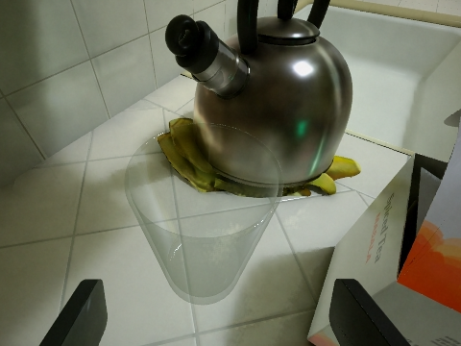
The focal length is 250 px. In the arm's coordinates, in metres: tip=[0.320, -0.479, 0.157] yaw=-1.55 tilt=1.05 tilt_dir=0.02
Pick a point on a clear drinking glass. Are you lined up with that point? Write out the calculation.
Clear drinking glass: pixel (198, 172)
Going straight down, the gripper lands at: (209, 334)
Error right in the image ≈ -0.010 m
Error up in the image ≈ 0.092 m
Image right, in the arm's axes = (cos(yaw), sin(yaw)) = (cos(-1.55), sin(-1.55)) = (0.021, -1.000)
Image up, in the arm's axes = (-sin(yaw), cos(yaw)) = (1.000, 0.021)
Move = error right × image right + error up × image up = -0.010 × (0.021, -1.000) + 0.092 × (1.000, 0.021) = (0.092, 0.012) m
Goal = tip + move = (0.320, -0.479) + (0.092, 0.012) = (0.412, -0.467) m
Distance to move = √(0.092² + 0.012²) = 0.093 m
Lined up (within 0.02 m)? 0.093 ≥ 0.02, so no
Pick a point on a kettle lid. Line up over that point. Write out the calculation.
Kettle lid: pixel (291, 36)
Going straight down, the gripper lands at: (209, 334)
Error right in the image ≈ 0.075 m
Error up in the image ≈ 0.211 m
Image right, in the arm's axes = (cos(yaw), sin(yaw)) = (cos(-1.55), sin(-1.55)) = (0.021, -1.000)
Image up, in the arm's axes = (-sin(yaw), cos(yaw)) = (1.000, 0.021)
Move = error right × image right + error up × image up = 0.075 × (0.021, -1.000) + 0.211 × (1.000, 0.021) = (0.213, -0.071) m
Goal = tip + move = (0.320, -0.479) + (0.213, -0.071) = (0.533, -0.550) m
Distance to move = √(0.213² + (-0.071)²) = 0.225 m
Lined up before the move (within 0.02 m)? 0.225 ≥ 0.02, so no
